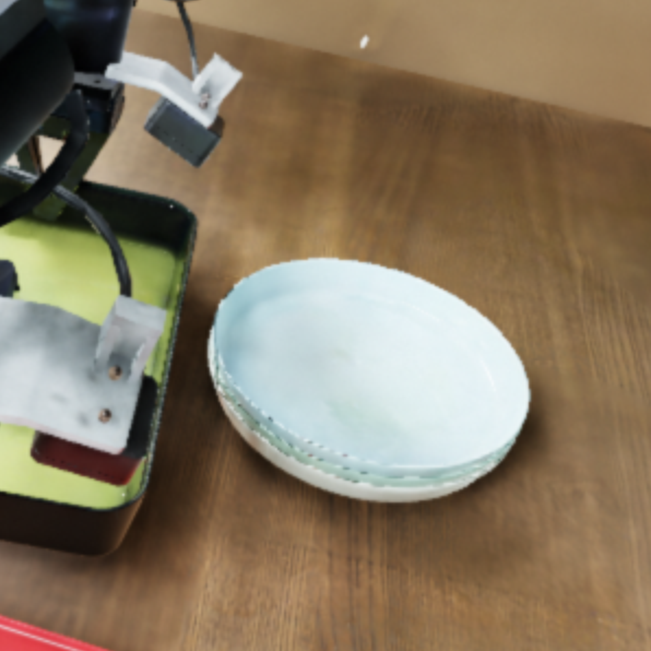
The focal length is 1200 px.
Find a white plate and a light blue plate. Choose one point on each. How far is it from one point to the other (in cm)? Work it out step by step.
White plate: pixel (376, 490), depth ≈ 62.3 cm
Light blue plate: pixel (300, 348), depth ≈ 70.7 cm
Gap across the image ≈ 8.0 cm
Depth gap = 70.7 - 62.3 = 8.4 cm
Total distance = sqrt(gap across the image^2 + depth gap^2) = sqrt(8.0^2 + 8.4^2) = 11.6 cm
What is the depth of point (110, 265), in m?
0.74
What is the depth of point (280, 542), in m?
0.61
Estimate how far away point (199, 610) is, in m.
0.57
